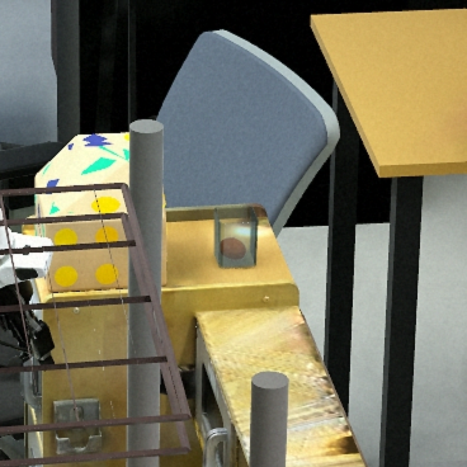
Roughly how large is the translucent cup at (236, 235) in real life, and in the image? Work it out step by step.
Actual span ~ 9.7 cm
Endpoints: (236, 205), (236, 267)
Apparent span = 267 - 205 = 62 px
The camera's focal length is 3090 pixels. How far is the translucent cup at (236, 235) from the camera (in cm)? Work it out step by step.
Depth = focal length * actual span / apparent span = 3090 * 9.7 / 62 = 483.4 cm
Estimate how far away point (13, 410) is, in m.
5.361
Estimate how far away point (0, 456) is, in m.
6.074
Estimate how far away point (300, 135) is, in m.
5.424
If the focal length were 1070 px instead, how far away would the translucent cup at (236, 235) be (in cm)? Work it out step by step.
Depth = focal length * actual span / apparent span = 1070 * 9.7 / 62 = 167.4 cm
